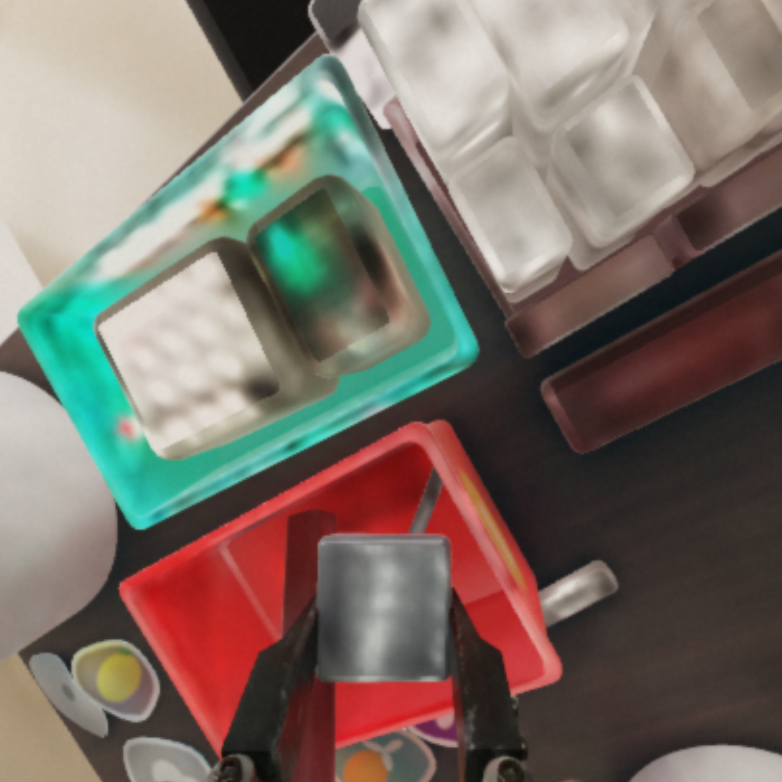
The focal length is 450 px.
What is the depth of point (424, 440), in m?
0.135
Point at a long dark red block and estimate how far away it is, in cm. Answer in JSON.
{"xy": [605, 388], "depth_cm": 14.8}
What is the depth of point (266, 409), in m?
0.157
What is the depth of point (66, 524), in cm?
20.7
